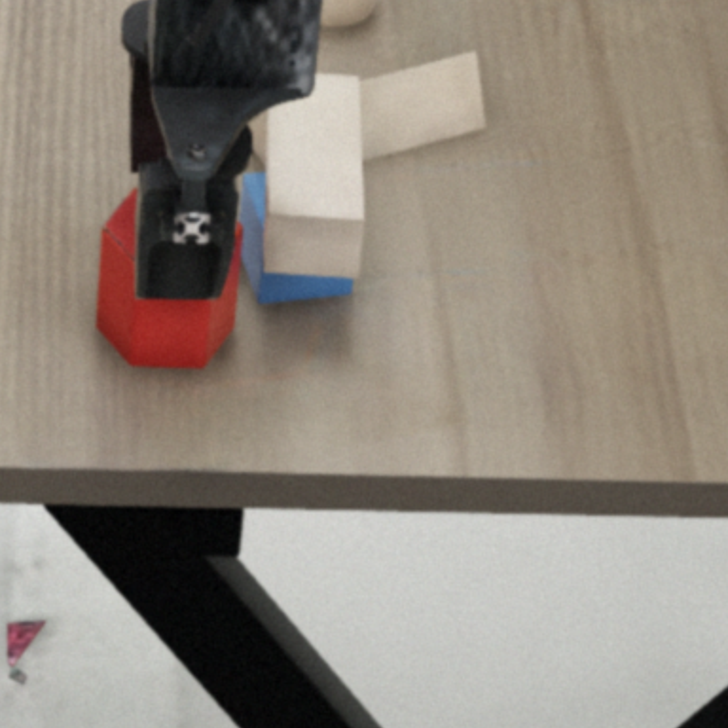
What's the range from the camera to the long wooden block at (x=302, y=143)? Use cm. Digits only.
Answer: 128
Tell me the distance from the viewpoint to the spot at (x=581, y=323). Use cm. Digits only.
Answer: 129
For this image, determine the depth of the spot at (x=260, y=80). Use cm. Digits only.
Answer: 119
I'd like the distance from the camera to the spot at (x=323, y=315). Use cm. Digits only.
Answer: 128
